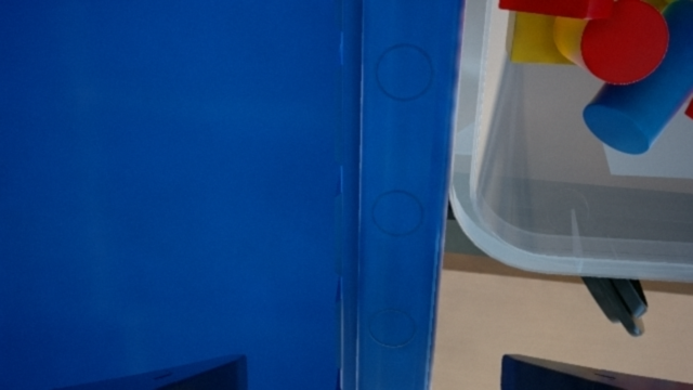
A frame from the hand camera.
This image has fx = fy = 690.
How far is the fingertip position from the spot at (95,104)? Don't use digits. -> twenty-five centimetres
How far do the fingertips need to slide left or right to match up with the spot at (188,322)? Don't use digits. -> eleven centimetres left
hmm, the spot at (243,90)... left of my hand or right? -> left
Checking: how far is the spot at (188,322) from my camera right now? Don't use digits. -> forty-three centimetres
By how much should the gripper move forward to bring its tips level with the spot at (243,90)? Don't use digits. -> nineteen centimetres
